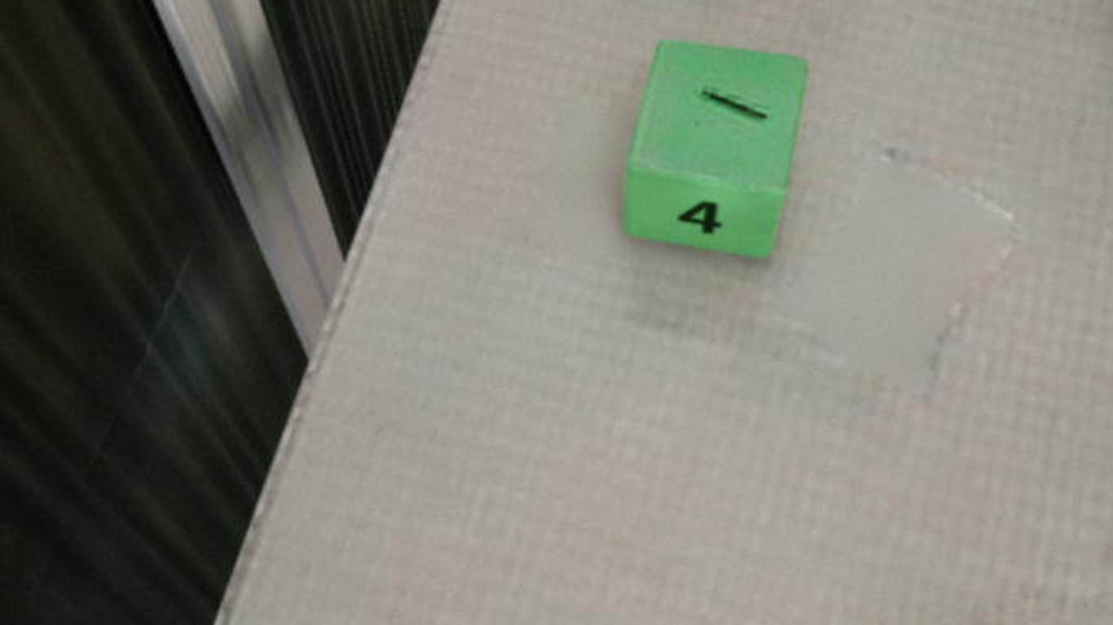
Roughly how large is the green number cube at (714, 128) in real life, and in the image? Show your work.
Physical size ≈ 9.7 cm
Edges: (693, 246), (730, 47)
Apparent size = sqrt((730 - 693)^2 + (246 - 47)^2) = 202 px
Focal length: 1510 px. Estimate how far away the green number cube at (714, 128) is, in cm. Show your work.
Depth = focal length * physical size / apparent size = 1510 * 9.7 / 202 = 72.5 cm
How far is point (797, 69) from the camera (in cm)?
70.1
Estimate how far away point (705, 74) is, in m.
0.699
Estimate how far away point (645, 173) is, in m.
0.676
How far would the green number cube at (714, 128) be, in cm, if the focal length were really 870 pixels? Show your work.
Depth = focal length * physical size / apparent size = 870 * 9.7 / 202 = 41.8 cm
